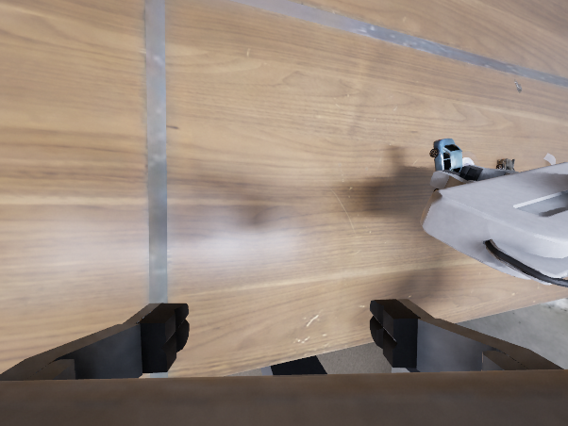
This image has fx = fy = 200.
Which has the lower depth value, the blue toy car @ [454, 160] or the spot at pixel [403, 14]? Answer: The blue toy car @ [454, 160] is closer to the camera.
In this photo, does the spot at pixel [310, 83] lie less than 48 centimeters from the point the shot was taken from? Answer: yes
Tell me how far into the scene the spot at pixel [202, 248] sits, measured from the camera. Use centimetres. Answer: The depth is 23.1 centimeters.
Depth to the spot at pixel [74, 319], please. Use centimetres. Answer: It's 19.6 centimeters away.
Which is the closer of the two, the spot at pixel [192, 77] or the spot at pixel [364, 106]? Answer: The spot at pixel [192, 77] is closest.
Find the depth of the spot at pixel [77, 85]. Use centimetres. Answer: That's 19.2 centimeters.
Now find how far the blue toy car @ [454, 160] is from the spot at pixel [202, 248]. Use centimetres. Answer: About 30.2 centimeters apart.
The spot at pixel [192, 77] to the spot at pixel [364, 106], how far, in centimetres? Answer: Looks like 23.0 centimeters.
